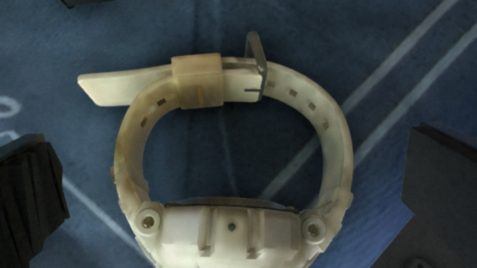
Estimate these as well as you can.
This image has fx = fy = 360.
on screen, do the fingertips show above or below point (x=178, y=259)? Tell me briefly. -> In the photo, the fingertips are above point (x=178, y=259).
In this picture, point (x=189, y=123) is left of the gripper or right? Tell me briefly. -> Point (x=189, y=123)? left.
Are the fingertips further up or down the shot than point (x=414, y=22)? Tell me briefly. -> In the shot, the fingertips appear further down.
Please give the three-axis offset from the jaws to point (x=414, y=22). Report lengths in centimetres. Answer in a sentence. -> Head 6.4 centimetres to the right, 3.3 centimetres up and 5.2 centimetres forward.
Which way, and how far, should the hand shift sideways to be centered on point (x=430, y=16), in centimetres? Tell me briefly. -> About 7.0 centimetres to the right, I think.
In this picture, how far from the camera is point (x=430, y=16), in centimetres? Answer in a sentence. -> That's 12.6 centimetres.
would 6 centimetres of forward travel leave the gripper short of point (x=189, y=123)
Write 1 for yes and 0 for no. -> 0
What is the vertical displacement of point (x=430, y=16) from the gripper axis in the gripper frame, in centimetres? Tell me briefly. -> 3.5 centimetres up relative to the gripper axis.
